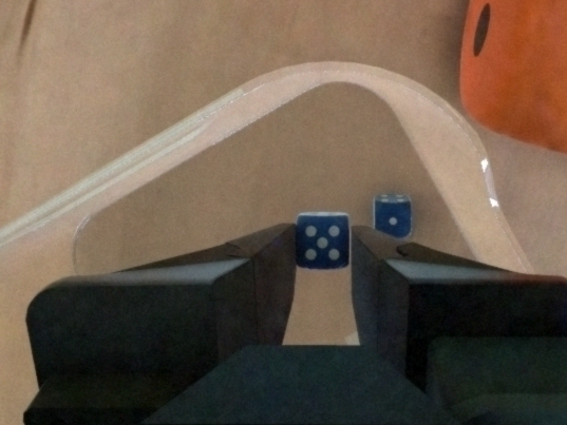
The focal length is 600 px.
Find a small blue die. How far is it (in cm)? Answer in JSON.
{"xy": [327, 237], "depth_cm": 15.3}
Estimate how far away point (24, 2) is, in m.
0.225
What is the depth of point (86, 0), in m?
0.225
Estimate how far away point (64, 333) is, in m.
0.089
